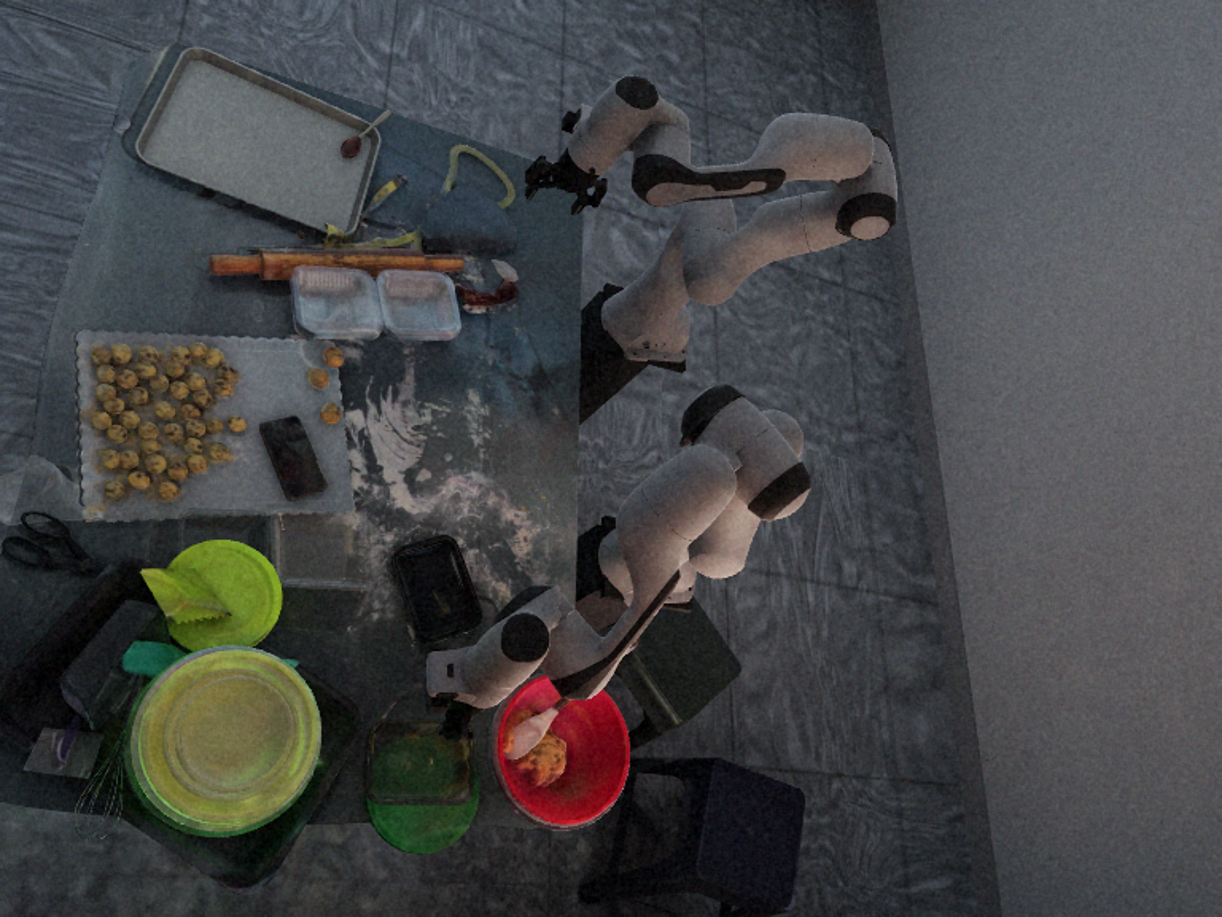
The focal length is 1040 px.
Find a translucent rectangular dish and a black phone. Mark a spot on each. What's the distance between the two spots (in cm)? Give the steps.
Translucent rectangular dish: at (409, 760), depth ~ 174.2 cm
Black phone: at (304, 464), depth ~ 184.8 cm
Offset across the image ~ 53.6 cm
Depth offset = 184.8 - 174.2 = 10.6 cm
Distance = sqrt(offset across the image**2 + depth offset**2) = sqrt(53.6**2 + 10.6**2) = 54.6 cm
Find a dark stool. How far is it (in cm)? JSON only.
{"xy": [732, 858], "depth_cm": 231.9}
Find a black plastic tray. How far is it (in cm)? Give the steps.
Pixel: (439, 561)
Edges: (420, 541), (454, 636)
Size in the image = sqrt((454 - 420)**2 + (636 - 541)**2) = 101 px
Real size ~ 18.3 cm
Depth = focal length * real size / size in the image = 1040 * 18.3 / 101 = 188.4 cm
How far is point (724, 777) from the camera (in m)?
2.385
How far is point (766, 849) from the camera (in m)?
2.368
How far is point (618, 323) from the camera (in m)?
2.267
